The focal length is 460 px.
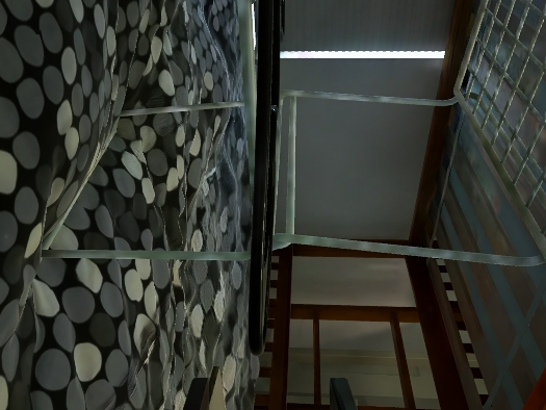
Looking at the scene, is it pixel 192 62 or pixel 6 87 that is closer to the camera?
pixel 6 87

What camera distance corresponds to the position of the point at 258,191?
200 mm

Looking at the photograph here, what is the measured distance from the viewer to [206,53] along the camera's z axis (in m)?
0.74

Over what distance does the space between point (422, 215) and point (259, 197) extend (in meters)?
1.76

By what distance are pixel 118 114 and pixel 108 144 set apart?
3.8cm

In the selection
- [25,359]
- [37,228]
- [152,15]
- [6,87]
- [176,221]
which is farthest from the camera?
[176,221]

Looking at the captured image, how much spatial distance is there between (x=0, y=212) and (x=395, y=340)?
1640 mm

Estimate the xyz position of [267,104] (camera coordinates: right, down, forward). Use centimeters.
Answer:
(-0.2, -4.2, 19.4)

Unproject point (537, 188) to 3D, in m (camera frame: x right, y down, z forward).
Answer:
(0.182, -0.011, 0.321)

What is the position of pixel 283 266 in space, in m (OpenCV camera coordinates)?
(0.043, 0.257, 1.919)

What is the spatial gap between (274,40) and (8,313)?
228 millimetres

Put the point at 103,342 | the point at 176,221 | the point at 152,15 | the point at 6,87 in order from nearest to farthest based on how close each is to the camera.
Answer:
the point at 6,87 < the point at 103,342 < the point at 152,15 < the point at 176,221

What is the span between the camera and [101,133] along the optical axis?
1.285 feet

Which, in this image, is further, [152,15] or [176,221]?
[176,221]

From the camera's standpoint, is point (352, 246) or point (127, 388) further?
point (127, 388)

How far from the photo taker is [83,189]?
0.44 m

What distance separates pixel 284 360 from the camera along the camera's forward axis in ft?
5.04

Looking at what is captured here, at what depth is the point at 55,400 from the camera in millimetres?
323

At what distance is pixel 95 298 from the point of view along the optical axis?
15.16 inches

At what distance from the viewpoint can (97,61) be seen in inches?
13.62

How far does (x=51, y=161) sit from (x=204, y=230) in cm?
53.0

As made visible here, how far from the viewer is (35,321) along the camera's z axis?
0.32 meters

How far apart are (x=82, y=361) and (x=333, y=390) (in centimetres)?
26.6
